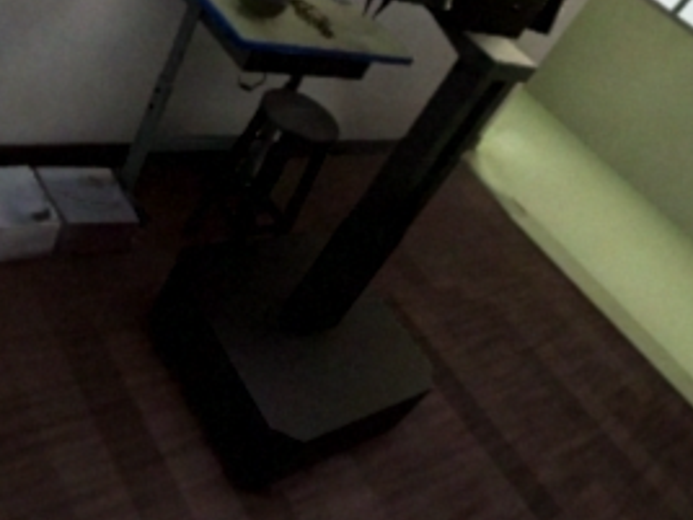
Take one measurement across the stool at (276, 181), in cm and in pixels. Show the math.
Actual size ~ 26.2 cm
Edges: (230, 154), (304, 198)
Apparent size = sqrt((304 - 230)**2 + (198 - 154)**2) = 86 px
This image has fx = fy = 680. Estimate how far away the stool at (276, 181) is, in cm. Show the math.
Depth = focal length * actual size / apparent size = 680 * 26.2 / 86 = 207.2 cm
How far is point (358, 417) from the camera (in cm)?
163.8
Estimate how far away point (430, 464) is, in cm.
198.4
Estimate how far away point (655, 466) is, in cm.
245.5
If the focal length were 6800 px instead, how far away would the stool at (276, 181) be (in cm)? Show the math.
Depth = focal length * actual size / apparent size = 6800 * 26.2 / 86 = 2071.6 cm
